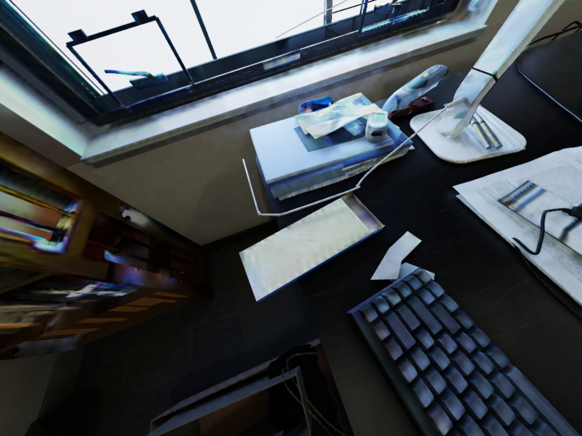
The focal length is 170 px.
Question: How far back from the lens is the white desk lamp @ [495, 63]? Roughly is fine. Reply in plain English.
Answer: Somewhere near 26 cm.

Question: For this photo, is the keyboard @ [491, 400] or the surface at [123, 430] closer to the camera? Reply in plain English.
Answer: The keyboard @ [491, 400], I think.

Question: Looking at this photo, is the surface at [529, 133] farther from the camera than the white flat box @ [265, 276]? Yes or no?
Answer: yes

